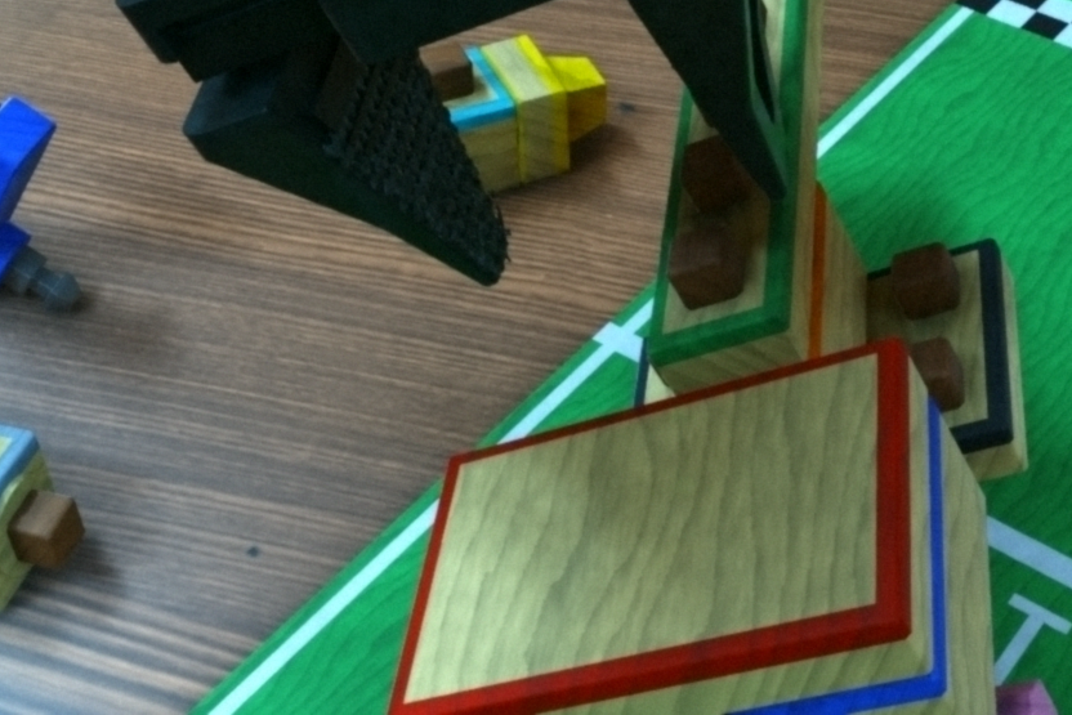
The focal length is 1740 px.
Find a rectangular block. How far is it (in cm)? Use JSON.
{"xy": [751, 559], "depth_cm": 29.0}
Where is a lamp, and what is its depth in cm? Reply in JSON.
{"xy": [566, 86], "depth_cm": 52.0}
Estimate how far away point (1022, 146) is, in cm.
53.5
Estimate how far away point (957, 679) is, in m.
0.287
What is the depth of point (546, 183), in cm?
52.9
